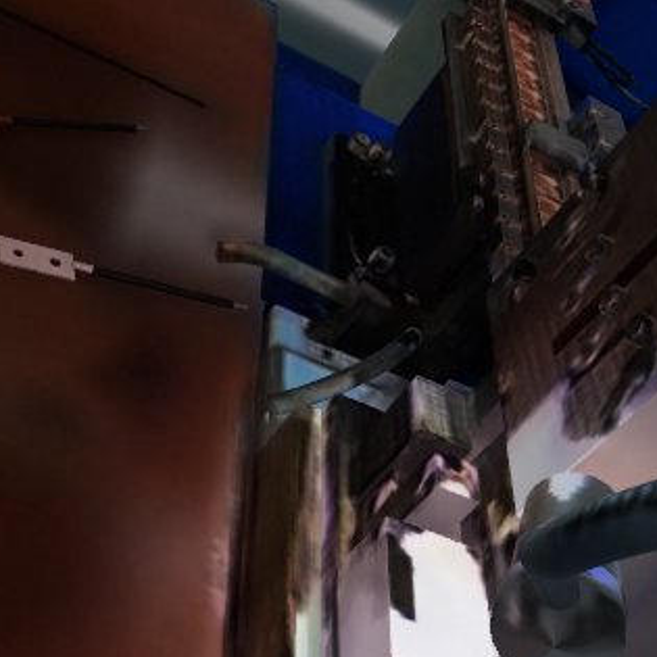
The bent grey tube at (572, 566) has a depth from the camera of 16.2 centimeters.
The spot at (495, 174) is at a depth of 50.3 centimeters.
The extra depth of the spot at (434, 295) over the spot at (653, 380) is 25.2 centimeters.
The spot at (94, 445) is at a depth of 41.6 centimeters.
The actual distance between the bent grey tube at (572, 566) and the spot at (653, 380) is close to 12.2 centimeters.
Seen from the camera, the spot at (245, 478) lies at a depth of 44.3 centimeters.
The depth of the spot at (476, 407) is 38.6 centimeters.
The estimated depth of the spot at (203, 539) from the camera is 41.3 centimeters.
